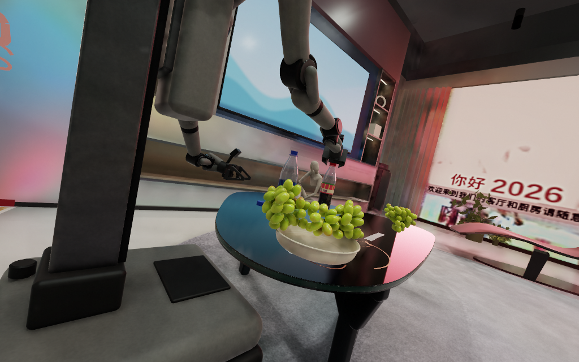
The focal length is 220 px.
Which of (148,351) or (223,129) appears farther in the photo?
(223,129)

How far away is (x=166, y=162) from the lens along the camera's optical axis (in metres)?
1.94

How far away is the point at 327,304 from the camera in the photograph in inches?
37.78

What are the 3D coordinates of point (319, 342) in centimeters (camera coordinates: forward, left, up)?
(73.3, -9.9, -53.7)

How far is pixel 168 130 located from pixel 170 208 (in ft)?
2.02

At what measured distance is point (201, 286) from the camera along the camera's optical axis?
22.64 inches

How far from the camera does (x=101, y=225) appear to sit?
0.43 metres

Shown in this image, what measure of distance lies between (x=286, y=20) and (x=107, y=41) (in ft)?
1.16

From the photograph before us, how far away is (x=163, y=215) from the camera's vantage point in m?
1.62

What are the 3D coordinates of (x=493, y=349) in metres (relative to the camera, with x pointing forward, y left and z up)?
(0.898, -0.832, -0.685)

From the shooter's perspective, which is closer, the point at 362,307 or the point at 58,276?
the point at 58,276

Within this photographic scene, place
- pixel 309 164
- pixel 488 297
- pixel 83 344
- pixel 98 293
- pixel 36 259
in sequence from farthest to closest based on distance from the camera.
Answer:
pixel 309 164 > pixel 488 297 > pixel 36 259 > pixel 98 293 > pixel 83 344

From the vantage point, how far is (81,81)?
14.65 inches

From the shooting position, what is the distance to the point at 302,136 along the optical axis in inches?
98.57

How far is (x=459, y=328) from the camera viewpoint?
0.99 meters

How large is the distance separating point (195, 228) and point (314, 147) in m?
1.65

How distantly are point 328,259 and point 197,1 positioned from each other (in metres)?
0.56

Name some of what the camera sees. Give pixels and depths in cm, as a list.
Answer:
- green grapes [278, 201]: 44.5 cm
- cola bottle [326, 195]: 102.3 cm
